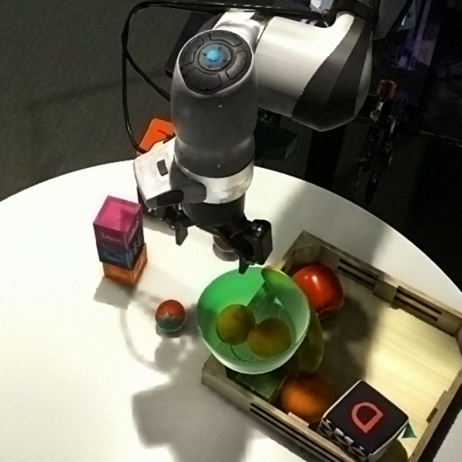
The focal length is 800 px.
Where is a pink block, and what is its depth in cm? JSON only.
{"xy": [113, 215], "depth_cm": 115.2}
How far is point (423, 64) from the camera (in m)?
1.424
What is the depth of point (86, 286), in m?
1.273
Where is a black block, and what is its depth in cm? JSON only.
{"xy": [349, 422], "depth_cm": 103.1}
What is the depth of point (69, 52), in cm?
261.1
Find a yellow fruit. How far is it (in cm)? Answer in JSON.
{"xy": [240, 327], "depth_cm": 109.8}
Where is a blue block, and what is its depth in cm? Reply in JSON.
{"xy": [109, 253], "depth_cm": 120.5}
